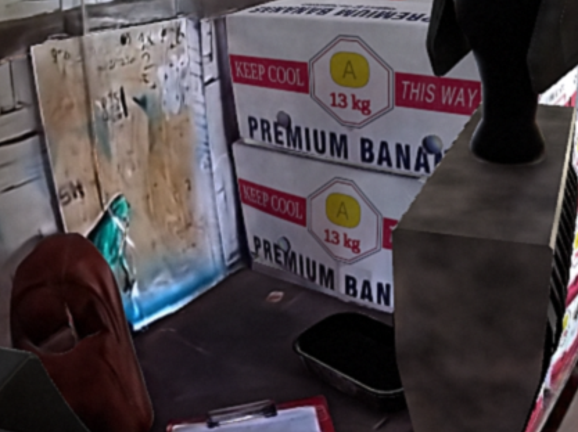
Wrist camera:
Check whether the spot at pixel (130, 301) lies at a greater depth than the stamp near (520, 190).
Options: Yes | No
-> Yes
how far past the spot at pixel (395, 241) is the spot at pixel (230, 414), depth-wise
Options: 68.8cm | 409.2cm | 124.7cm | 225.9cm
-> 68.8cm
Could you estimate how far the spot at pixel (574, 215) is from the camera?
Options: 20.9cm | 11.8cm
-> 20.9cm
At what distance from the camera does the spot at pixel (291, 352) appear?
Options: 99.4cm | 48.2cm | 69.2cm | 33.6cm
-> 99.4cm
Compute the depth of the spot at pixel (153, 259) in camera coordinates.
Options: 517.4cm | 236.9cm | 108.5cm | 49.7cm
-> 108.5cm
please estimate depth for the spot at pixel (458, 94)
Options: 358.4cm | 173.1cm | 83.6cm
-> 83.6cm
